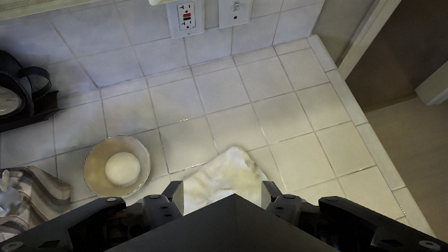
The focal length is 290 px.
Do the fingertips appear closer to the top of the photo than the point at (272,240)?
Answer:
yes
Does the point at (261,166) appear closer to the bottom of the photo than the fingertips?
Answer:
no
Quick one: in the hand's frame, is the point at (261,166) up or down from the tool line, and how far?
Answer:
down: 6.3cm
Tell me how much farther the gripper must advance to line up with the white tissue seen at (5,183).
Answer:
26.7cm
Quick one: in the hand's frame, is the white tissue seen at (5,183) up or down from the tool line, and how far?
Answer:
down: 5.9cm
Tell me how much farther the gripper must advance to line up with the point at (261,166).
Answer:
42.4cm
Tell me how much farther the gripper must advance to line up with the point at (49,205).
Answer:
30.8cm
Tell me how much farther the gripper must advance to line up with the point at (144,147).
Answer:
37.5cm
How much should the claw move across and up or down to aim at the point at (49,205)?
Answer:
left: 30.3cm, down: 10.8cm
